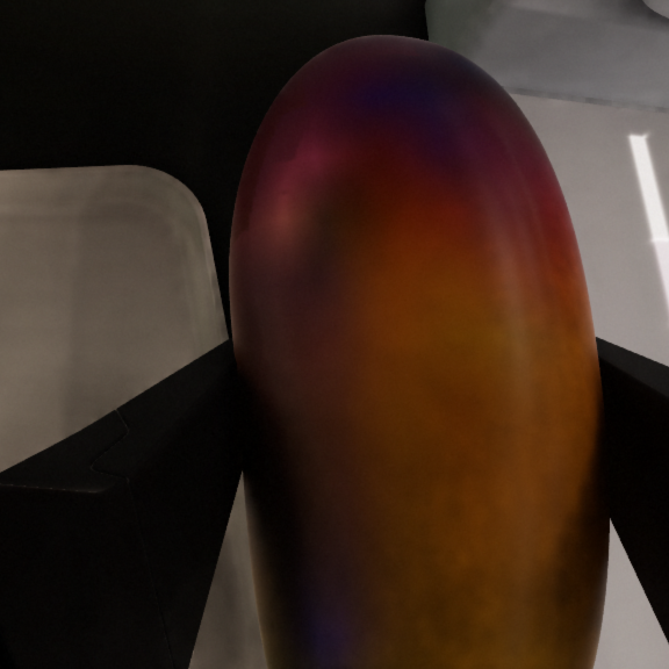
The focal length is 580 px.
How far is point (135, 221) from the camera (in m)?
0.267
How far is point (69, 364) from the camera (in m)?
0.242
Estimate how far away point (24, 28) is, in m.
0.285
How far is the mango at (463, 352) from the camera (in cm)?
8.7
